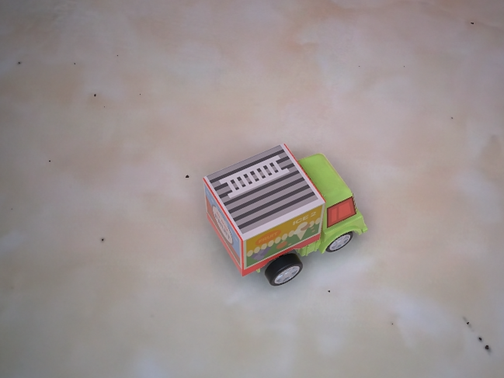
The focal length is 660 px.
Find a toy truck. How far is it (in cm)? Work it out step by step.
Pixel: (282, 198)
Opposite edges: (223, 243), (338, 173)
Apparent span = sqrt((338 - 223)^2 + (243 - 173)^2) = 135 px
True span ≈ 4.3 cm
Depth = focal length * true span / apparent span = 660 * 4.3 / 135 = 21.0 cm
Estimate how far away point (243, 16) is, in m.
0.289
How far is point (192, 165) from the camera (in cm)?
24.7
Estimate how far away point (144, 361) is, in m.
0.208
